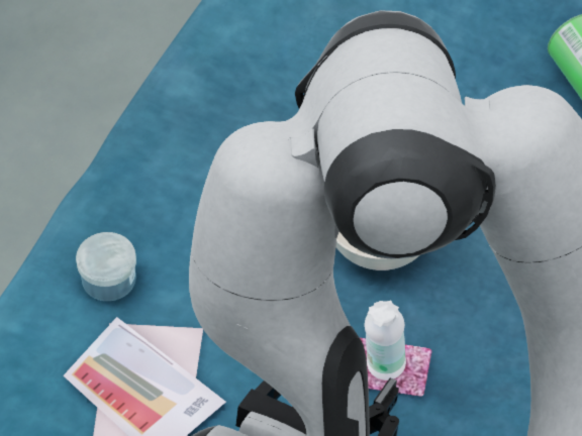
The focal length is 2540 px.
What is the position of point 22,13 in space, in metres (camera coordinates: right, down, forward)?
(-0.387, -0.295, 3.671)

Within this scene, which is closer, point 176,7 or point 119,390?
point 119,390

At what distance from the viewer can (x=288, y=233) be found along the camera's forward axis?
1880 millimetres

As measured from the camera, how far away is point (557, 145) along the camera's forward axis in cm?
185.5

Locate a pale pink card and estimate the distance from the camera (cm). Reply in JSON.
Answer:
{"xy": [188, 356], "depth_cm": 246.9}

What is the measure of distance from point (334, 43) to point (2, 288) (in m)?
1.554

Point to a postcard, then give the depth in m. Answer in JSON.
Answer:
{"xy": [143, 408], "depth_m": 2.433}

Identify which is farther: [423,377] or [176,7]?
[176,7]

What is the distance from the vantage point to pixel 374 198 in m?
1.791

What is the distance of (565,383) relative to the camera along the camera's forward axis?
1.964 metres

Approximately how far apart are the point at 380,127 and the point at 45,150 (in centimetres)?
176.3

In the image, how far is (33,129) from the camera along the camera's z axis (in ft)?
11.638

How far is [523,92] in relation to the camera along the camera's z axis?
6.171 ft

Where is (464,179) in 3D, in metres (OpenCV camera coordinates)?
(0.123, -0.028, 1.807)

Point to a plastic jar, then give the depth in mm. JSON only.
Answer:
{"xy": [118, 290], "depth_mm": 2498}

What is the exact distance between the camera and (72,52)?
362.6cm

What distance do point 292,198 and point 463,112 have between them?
0.140 metres

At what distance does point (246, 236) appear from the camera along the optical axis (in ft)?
6.177

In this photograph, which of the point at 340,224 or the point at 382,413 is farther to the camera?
the point at 382,413

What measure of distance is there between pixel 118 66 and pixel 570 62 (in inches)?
44.58
